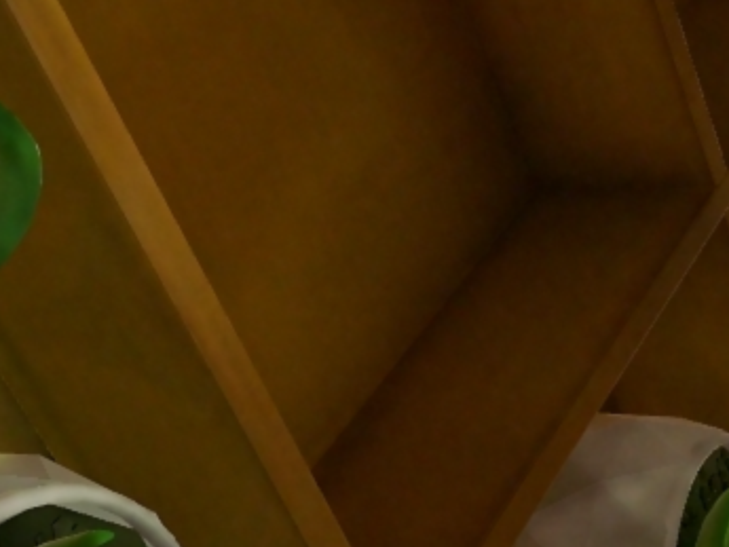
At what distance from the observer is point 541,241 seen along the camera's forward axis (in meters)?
0.300

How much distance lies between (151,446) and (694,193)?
0.465ft

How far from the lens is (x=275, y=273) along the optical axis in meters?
0.254

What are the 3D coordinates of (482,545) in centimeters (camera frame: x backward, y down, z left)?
(-22.9, 4.4, -1.9)

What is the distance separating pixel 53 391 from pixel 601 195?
0.473 ft

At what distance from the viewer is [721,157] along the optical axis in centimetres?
29.5

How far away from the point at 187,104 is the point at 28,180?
11.4 cm

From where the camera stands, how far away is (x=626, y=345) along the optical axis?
0.264 meters

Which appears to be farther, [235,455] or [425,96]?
[425,96]

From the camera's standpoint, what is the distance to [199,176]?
239 millimetres

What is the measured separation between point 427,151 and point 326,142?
0.032 m

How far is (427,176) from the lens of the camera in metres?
0.289

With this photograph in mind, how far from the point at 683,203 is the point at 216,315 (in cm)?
14.1

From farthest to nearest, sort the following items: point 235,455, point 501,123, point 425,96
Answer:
point 501,123 → point 425,96 → point 235,455

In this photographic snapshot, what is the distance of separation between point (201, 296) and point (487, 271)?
12.8cm

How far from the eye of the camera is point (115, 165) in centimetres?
16.7

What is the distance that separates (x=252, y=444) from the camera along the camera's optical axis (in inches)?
7.34

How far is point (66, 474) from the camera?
0.586ft

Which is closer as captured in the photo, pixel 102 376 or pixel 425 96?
pixel 102 376

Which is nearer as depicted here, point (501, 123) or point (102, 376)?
point (102, 376)

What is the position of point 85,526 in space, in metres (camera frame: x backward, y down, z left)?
(-0.173, 0.032, 0.035)

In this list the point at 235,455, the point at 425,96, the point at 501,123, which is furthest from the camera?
the point at 501,123

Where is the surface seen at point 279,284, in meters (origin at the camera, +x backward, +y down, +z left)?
(-0.255, 0.002, 0.015)
